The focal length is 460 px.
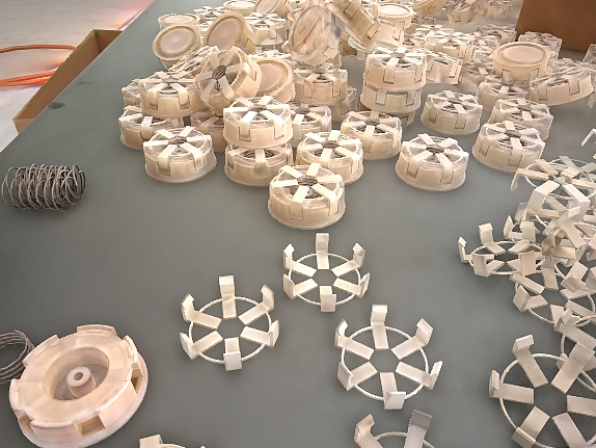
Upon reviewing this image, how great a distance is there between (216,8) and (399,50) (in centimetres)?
42.5

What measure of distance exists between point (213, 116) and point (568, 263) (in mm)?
336

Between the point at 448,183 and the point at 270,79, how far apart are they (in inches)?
7.96

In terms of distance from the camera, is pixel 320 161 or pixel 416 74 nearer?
pixel 320 161

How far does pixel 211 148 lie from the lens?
0.420 m

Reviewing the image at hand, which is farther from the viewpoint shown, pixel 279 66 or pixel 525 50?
pixel 525 50

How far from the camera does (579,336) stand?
10.55 inches

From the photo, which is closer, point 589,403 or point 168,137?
point 589,403

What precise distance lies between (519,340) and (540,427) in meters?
0.044

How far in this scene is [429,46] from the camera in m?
0.582

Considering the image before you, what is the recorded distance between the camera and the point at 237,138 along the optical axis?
0.405 metres

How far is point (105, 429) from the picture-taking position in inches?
8.96

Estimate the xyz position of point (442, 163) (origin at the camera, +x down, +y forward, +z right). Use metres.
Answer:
(-0.052, 0.394, 0.126)

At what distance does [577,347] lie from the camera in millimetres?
237

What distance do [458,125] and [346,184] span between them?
0.162 metres

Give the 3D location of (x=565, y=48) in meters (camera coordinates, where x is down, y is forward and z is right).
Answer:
(-0.278, 0.718, 0.424)

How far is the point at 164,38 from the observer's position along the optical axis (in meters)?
0.603

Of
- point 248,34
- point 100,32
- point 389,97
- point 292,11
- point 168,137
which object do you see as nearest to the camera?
point 168,137

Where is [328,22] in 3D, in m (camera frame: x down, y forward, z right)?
(-0.204, 0.466, 0.031)

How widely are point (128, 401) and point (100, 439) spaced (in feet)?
0.067

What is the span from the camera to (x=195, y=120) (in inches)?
18.29

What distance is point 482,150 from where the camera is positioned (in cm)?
44.1

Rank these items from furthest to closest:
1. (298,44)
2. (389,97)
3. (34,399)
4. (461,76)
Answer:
(461,76) > (298,44) > (389,97) > (34,399)
